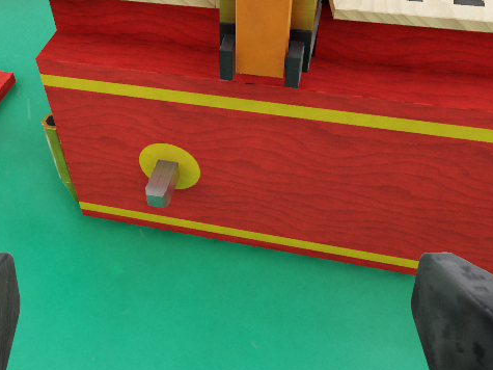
Quick one: fingertip distance to point (170, 53)?
Answer:
around 17.1 centimeters
